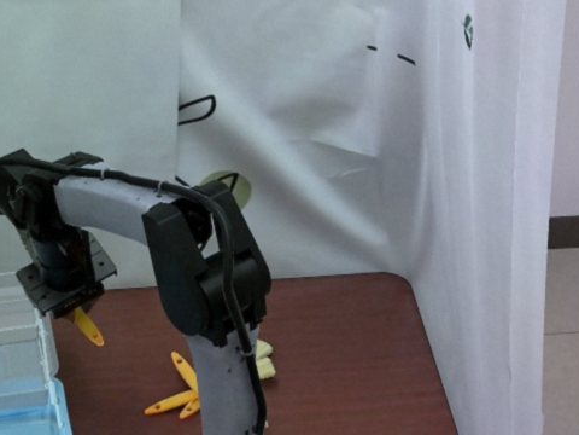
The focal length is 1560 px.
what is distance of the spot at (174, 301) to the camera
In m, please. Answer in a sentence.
It's roughly 1.50 m from the lens.
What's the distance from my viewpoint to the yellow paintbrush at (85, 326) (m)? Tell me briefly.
1.85 m or so.
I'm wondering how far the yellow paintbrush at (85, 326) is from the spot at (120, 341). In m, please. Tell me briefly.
About 0.19 m, straight-line.
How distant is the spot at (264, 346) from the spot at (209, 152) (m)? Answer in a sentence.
I get 0.26 m.
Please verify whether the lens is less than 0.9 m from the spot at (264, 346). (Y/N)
N.
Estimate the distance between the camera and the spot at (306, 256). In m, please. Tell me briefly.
Around 2.14 m.
